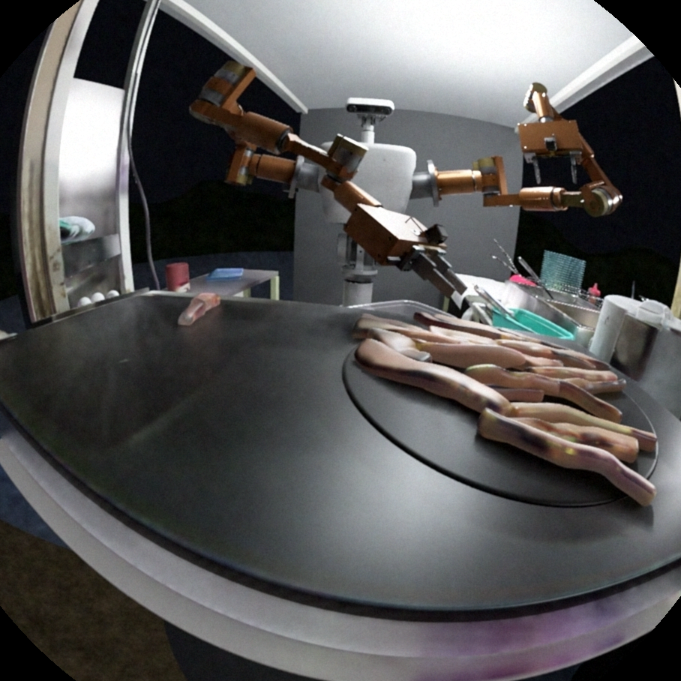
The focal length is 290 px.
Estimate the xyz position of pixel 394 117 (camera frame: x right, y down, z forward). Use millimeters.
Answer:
(386, -1564, 1633)

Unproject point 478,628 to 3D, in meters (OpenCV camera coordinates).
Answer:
(0.059, 0.121, 0.072)

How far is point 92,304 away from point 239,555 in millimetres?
524

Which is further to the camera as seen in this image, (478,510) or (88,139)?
(88,139)

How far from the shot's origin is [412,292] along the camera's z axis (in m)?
2.097

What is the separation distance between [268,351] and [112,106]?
88.1 centimetres

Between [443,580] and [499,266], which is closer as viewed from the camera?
[443,580]

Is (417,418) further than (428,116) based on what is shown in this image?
No

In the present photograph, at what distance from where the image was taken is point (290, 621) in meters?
0.093

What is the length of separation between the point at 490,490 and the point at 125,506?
167mm

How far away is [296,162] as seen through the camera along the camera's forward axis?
807mm

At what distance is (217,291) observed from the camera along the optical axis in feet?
3.307

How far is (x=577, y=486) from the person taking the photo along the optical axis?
0.109m

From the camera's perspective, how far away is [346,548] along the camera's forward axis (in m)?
0.091

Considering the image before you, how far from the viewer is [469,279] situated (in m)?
1.424

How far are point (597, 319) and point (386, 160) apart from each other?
863 millimetres

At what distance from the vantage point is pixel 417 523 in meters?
0.103

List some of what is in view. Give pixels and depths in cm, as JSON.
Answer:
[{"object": "meat strip", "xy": [418, 373], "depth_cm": 20.6}]
